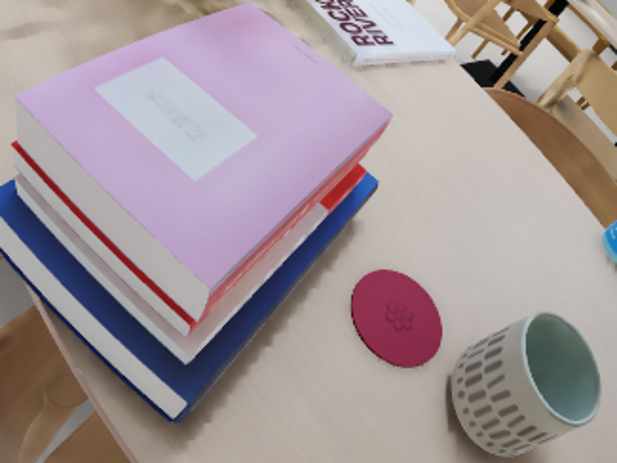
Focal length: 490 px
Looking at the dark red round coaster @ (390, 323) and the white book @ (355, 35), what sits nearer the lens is the dark red round coaster.
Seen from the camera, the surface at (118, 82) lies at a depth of 0.253 m.
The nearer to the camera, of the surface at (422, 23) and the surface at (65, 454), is the surface at (65, 454).
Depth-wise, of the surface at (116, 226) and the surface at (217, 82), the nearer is the surface at (116, 226).
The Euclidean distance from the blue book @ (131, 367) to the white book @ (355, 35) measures 0.504 m.
